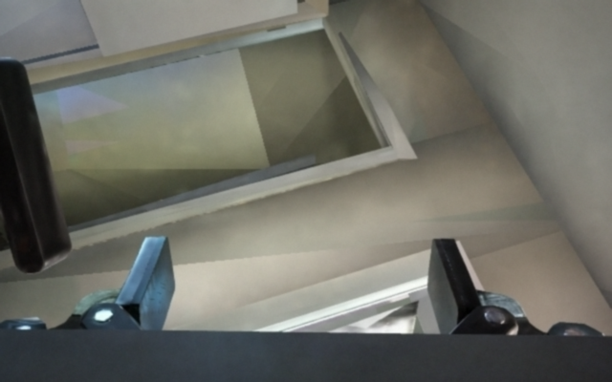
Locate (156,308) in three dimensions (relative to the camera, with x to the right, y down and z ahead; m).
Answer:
(-0.045, 0.035, 0.174)

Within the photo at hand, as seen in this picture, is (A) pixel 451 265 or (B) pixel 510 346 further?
(A) pixel 451 265

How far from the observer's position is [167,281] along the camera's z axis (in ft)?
0.613

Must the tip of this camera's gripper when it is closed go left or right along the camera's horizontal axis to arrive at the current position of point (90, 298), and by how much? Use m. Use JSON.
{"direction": "left", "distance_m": 0.058}

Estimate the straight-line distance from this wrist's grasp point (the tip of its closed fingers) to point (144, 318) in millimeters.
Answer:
64

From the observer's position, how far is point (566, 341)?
2.3 centimetres

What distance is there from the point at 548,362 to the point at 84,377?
1.6cm

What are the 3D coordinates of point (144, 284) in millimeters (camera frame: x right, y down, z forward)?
(-46, 26, 165)

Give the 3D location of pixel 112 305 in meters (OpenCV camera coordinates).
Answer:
(-0.051, 0.030, 0.153)

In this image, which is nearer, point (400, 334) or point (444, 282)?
point (400, 334)

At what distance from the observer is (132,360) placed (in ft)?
0.066

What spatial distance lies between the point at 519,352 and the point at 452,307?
147mm

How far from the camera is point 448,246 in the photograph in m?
0.183

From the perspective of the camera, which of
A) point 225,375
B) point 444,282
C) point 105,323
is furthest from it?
point 444,282

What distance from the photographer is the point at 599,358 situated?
0.070 ft

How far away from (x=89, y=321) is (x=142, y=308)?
16 millimetres

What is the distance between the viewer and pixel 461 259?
17.7cm

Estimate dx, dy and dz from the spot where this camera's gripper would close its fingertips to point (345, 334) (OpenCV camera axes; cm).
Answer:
(0.4, -1.2, -18.3)

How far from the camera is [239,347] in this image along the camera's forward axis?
0.022m

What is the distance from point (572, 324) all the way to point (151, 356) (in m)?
0.148

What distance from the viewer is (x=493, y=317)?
148mm

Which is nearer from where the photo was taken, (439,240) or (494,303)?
(494,303)

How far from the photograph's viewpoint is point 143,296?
6.30 inches

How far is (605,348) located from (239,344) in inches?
0.55

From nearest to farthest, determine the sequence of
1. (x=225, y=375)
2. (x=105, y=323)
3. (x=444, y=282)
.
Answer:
(x=225, y=375), (x=105, y=323), (x=444, y=282)
